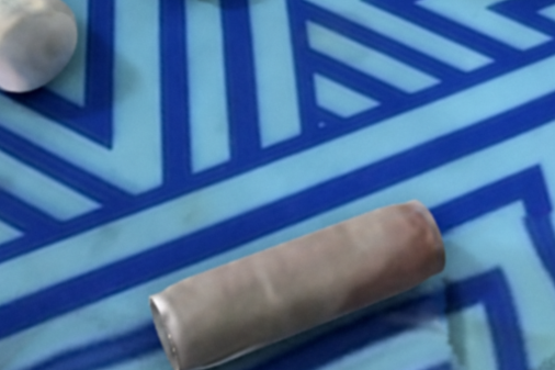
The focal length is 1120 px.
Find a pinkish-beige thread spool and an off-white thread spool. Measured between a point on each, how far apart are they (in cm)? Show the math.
Pinkish-beige thread spool: at (204, 312), depth ≈ 22.0 cm
Off-white thread spool: at (30, 43), depth ≈ 26.1 cm
Gap across the image ≈ 7.4 cm
Depth gap = 26.1 − 22.0 = 4.1 cm
Straight-line distance = √(gap across the image² + depth gap²) = √(7.4² + 4.1²) = 8.5 cm
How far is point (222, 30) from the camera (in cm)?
29.3
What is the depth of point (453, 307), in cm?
24.6
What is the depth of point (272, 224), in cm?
25.6
